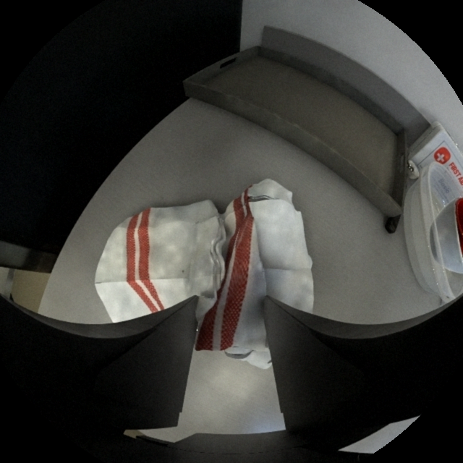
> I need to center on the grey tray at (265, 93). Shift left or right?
right
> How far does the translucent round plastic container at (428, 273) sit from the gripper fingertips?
30.6 cm
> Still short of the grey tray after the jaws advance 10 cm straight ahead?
yes
